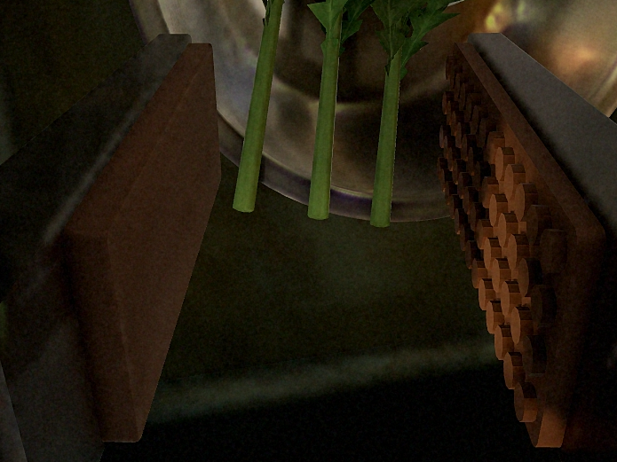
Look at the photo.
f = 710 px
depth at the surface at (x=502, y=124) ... 2.7 inches.
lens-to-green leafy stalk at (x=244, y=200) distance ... 10.9 inches.
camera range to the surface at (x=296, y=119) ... 14.8 inches.
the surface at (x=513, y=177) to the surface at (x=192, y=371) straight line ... 13.9 inches.
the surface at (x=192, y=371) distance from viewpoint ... 15.5 inches.
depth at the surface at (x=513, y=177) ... 2.4 inches.
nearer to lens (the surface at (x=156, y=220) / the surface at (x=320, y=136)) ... The surface at (x=156, y=220).
